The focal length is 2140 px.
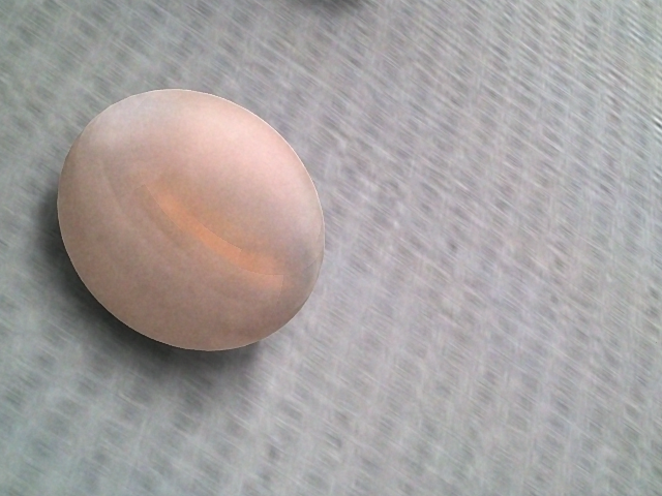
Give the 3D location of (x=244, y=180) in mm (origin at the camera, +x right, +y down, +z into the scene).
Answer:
(-19, -15, 465)

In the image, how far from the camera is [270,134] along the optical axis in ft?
1.579

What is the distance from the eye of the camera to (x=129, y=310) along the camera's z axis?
46.8 cm

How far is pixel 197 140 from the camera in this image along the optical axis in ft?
1.527

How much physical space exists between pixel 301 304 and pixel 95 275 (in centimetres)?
4.8

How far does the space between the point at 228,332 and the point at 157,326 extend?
0.015 meters

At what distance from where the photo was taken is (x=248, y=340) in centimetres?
47.8

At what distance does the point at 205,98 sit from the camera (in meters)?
0.480

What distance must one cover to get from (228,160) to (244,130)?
0.039ft

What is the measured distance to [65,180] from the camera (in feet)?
1.549

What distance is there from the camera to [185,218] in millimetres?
458

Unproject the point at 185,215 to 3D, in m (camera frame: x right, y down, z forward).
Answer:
(-0.031, -0.007, 0.458)

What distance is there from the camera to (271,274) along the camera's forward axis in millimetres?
467

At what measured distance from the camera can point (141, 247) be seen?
18.03 inches

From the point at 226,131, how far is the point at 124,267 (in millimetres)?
38

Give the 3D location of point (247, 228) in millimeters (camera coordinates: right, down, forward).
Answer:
(-18, -4, 462)

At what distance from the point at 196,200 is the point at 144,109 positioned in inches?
1.09
